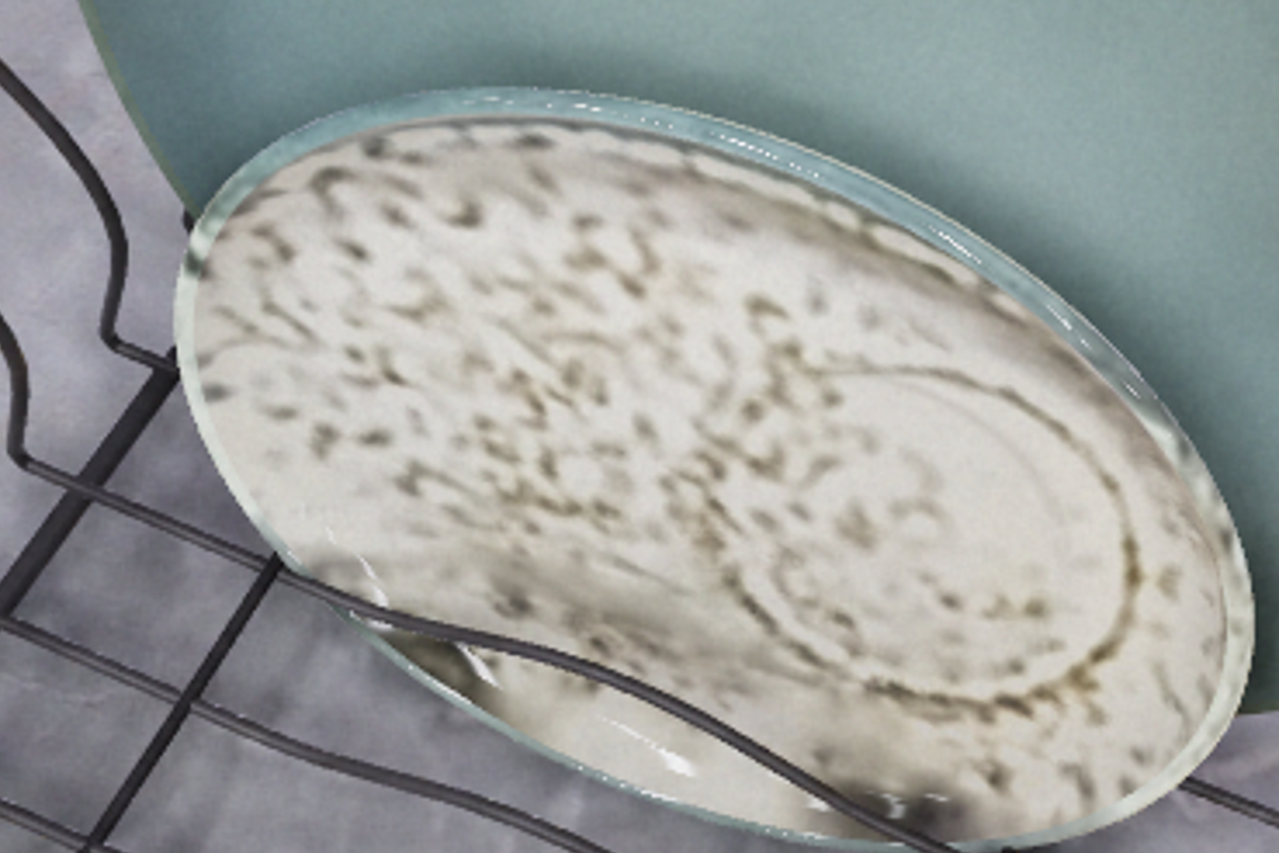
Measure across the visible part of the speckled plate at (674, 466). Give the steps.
Actual span: about 16.2 cm
Opposite edges: (205, 215), (1251, 653)
Apparent span = sqrt((1251 - 205)^2 + (653 - 215)^2) = 1134 px
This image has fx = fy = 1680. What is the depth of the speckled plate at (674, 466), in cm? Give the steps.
Distance = focal length * actual span / apparent span = 1680 * 16.2 / 1134 = 24.0 cm
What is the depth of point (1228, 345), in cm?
23.1
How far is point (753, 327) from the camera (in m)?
0.236
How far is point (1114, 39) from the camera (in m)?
0.200
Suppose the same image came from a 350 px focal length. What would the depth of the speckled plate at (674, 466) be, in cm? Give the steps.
Distance = focal length * actual span / apparent span = 350 * 16.2 / 1134 = 5.0 cm
